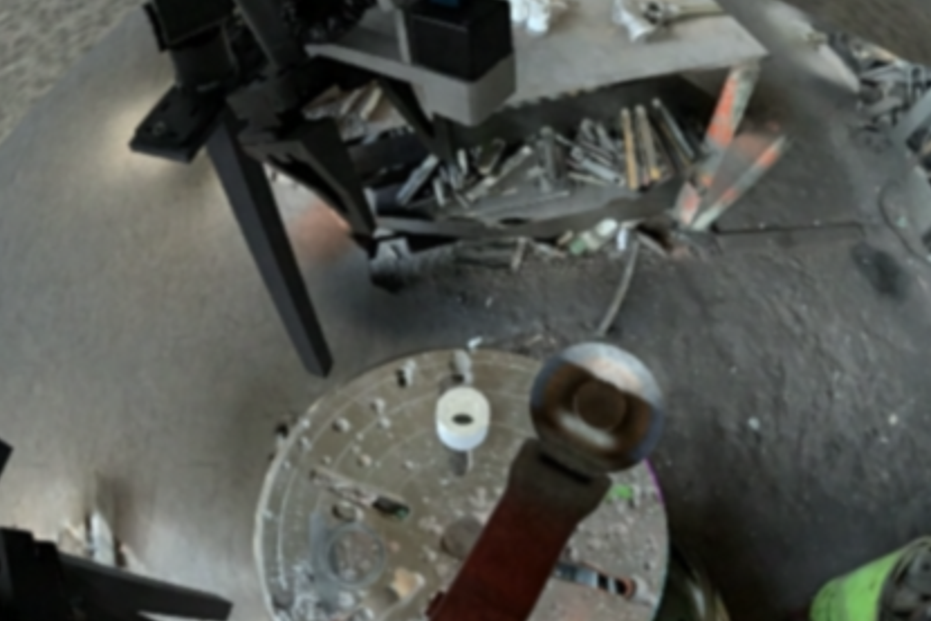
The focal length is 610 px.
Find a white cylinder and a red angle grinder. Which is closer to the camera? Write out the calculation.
White cylinder: at (458, 418), depth ≈ 41.8 cm
Red angle grinder: at (588, 431), depth ≈ 34.2 cm
Comparison: 34.2 < 41.8
Answer: red angle grinder
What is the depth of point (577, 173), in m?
1.114
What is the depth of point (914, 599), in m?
0.689
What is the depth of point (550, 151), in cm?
113.3
